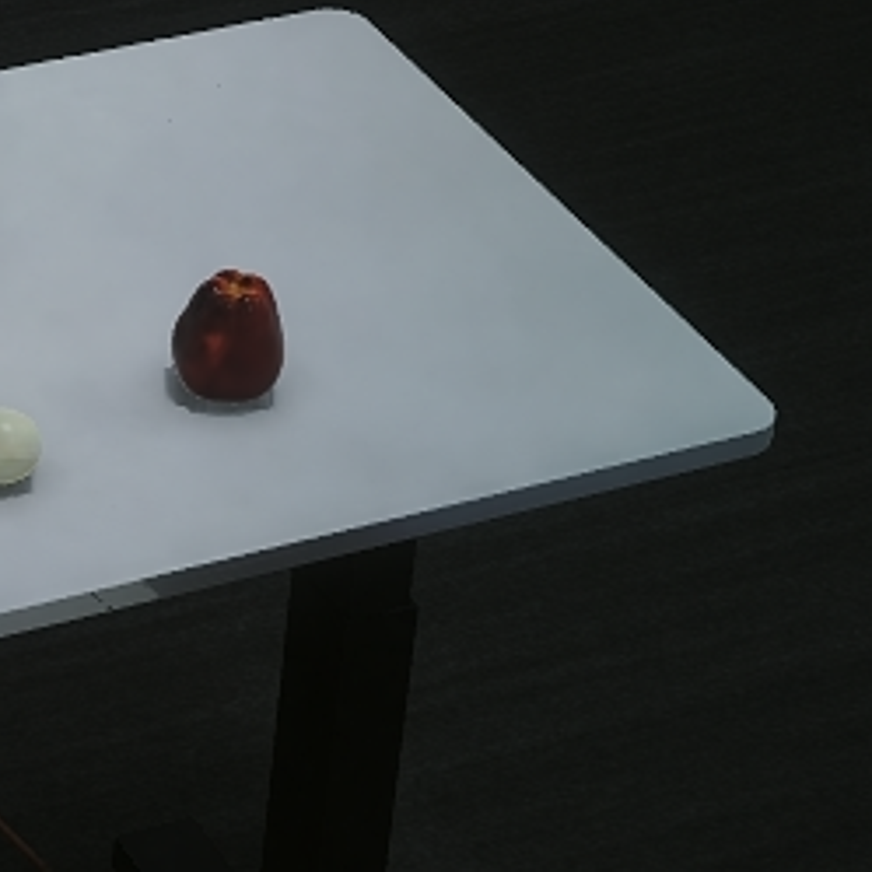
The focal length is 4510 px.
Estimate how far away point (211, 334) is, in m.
2.89
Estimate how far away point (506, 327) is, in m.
3.01
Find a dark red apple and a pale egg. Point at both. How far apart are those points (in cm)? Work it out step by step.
Dark red apple: pixel (225, 334), depth ≈ 288.6 cm
Pale egg: pixel (1, 439), depth ≈ 281.1 cm
Difference in the image plane ≈ 16.0 cm
Depth difference = 288.6 - 281.1 = 7.5 cm
Total distance = sqrt(difference in the image plane^2 + depth difference^2) = sqrt(16.0^2 + 7.5^2) = 17.7 cm
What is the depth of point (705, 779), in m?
3.81
